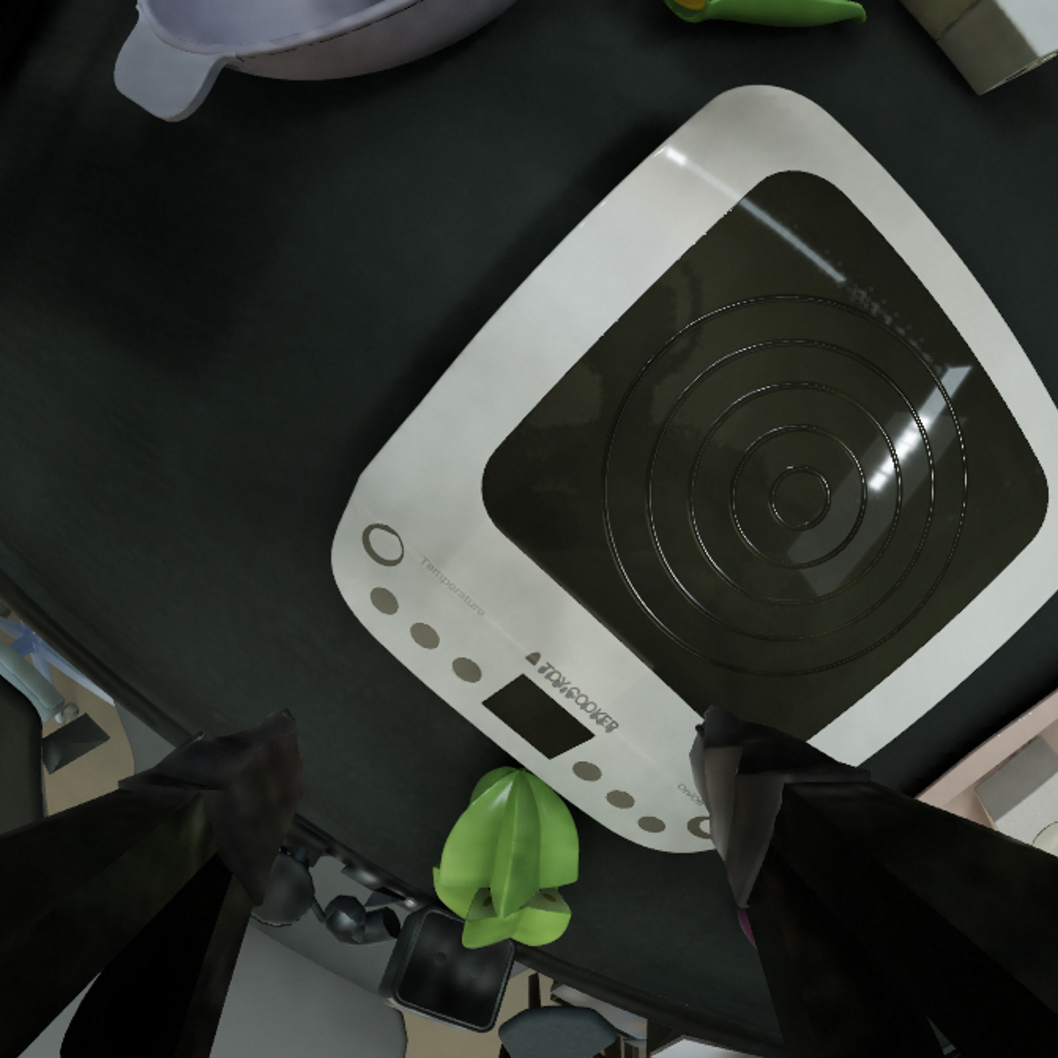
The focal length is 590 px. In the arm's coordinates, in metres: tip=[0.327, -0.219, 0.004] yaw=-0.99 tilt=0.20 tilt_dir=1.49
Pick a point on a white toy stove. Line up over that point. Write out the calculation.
White toy stove: pixel (752, 336)
Going straight down, the gripper lands at: (539, 595)
Gap right in the image: about 0.046 m
Gap up in the image: about 0.063 m
Image right, in the arm's axes = (cos(yaw), sin(yaw)) = (cos(-0.99), sin(-0.99)) = (0.549, -0.836)
Image up, in the arm's axes = (-sin(yaw), cos(yaw)) = (0.836, 0.549)
Move = gap right * image right + gap up * image up = 0.046 * (0.549, -0.836) + 0.063 * (0.836, 0.549) = (0.078, -0.004) m
New position = tip + move = (0.327, -0.219) + (0.078, -0.004) = (0.405, -0.223) m
Distance to move = sqrt(0.078^2 + (-0.004)^2) = 0.078 m
Already lined up (within 0.02 m)? 0.078 >= 0.02, so no
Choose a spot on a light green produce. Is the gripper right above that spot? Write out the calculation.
Light green produce: pixel (511, 815)
Going straight down, the gripper lands at: (539, 595)
Gap right in the image: about -0.008 m
Gap up in the image: about -0.075 m
Image right, in the arm's axes = (cos(yaw), sin(yaw)) = (cos(-0.99), sin(-0.99)) = (0.549, -0.836)
Image up, in the arm's axes = (-sin(yaw), cos(yaw)) = (0.836, 0.549)
Move = gap right * image right + gap up * image up = -0.008 * (0.549, -0.836) + (-0.075) * (0.836, 0.549) = (-0.067, -0.034) m
New position = tip + move = (0.327, -0.219) + (-0.067, -0.034) = (0.260, -0.253) m
Distance to move = sqrt((-0.067)^2 + (-0.034)^2) = 0.075 m
Lined up (within 0.02 m)? 0.075 >= 0.02, so no
